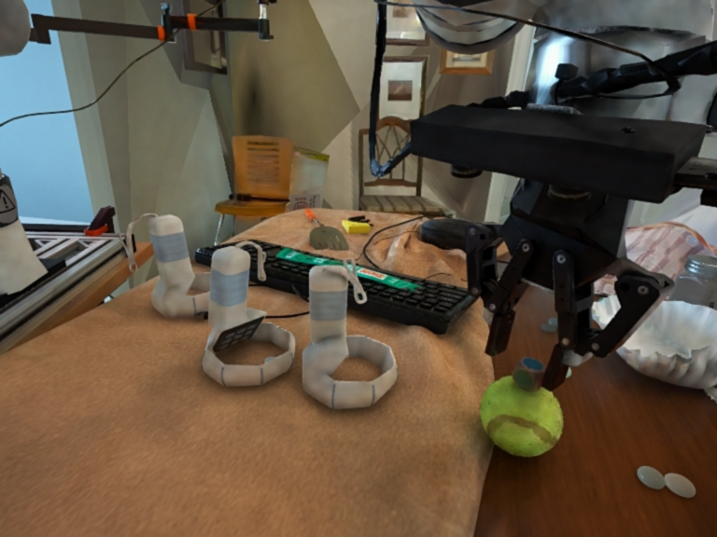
the green packaging at x=399, y=282 depth estimate = 57.5 cm
the point at x=119, y=259 distance from lens = 76.8 cm
the white controller at x=322, y=356/the point at x=52, y=296 farther from lens = the point at x=52, y=296
viewer distance to the colour die at x=531, y=372 = 31.5 cm
distance camera to the point at x=114, y=523 = 26.5 cm
closer to viewer the tennis ball at x=514, y=433 vs the point at x=279, y=222 = the tennis ball at x=514, y=433
the point at x=285, y=387 depth from viewpoint = 39.7 cm
the point at x=533, y=309 compared to the point at x=508, y=131, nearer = the point at x=508, y=131
